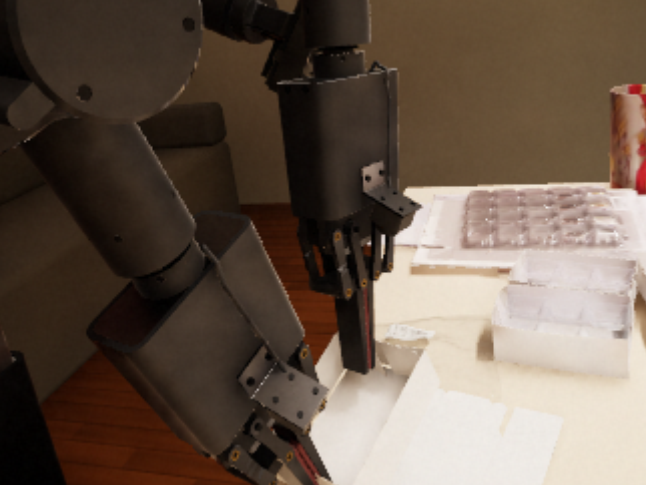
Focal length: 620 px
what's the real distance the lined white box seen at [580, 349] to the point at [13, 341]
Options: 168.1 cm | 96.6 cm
168.1 cm

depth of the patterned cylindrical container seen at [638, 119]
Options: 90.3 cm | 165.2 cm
90.3 cm

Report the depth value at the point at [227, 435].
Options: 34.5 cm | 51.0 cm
34.5 cm

